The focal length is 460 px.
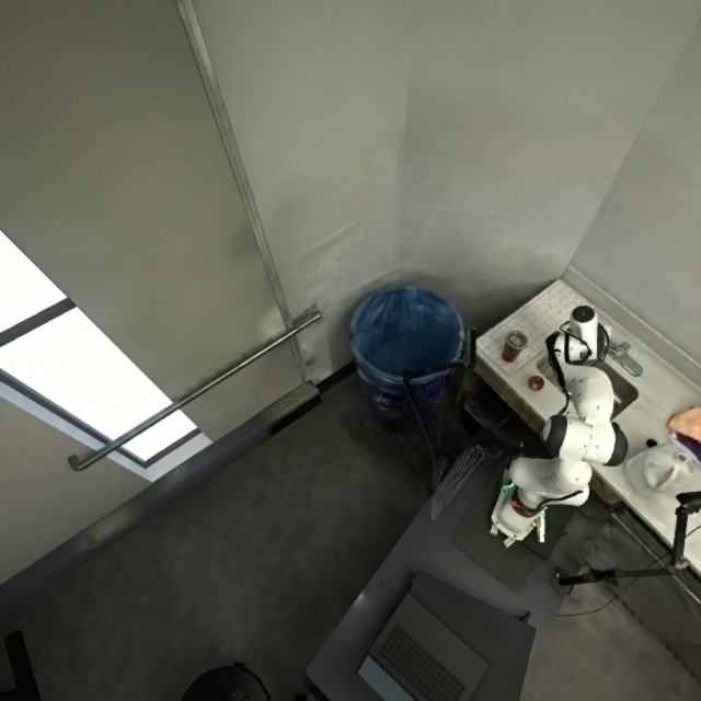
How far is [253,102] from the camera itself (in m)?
1.33

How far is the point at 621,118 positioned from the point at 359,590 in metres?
2.41

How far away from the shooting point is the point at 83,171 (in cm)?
117.6

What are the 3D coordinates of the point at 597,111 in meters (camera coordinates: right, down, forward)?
(0.846, -0.820, 1.572)

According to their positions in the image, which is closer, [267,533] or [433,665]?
[433,665]

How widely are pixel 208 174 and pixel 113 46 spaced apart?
0.41m

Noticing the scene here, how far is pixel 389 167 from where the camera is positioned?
6.146ft

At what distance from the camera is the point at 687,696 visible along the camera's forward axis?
7.026ft

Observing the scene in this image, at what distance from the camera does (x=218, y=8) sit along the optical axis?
1.11 m

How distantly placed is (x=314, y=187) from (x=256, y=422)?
1466 mm

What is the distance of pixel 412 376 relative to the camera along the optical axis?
5.861 ft

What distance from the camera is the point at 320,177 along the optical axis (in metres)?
1.69

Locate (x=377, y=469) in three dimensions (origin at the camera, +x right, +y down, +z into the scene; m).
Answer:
(0.161, 0.713, 2.755)

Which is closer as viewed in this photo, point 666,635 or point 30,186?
point 30,186

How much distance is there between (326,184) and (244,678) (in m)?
2.00

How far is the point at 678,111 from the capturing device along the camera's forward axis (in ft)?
4.81

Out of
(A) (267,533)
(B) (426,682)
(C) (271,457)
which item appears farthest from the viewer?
(C) (271,457)
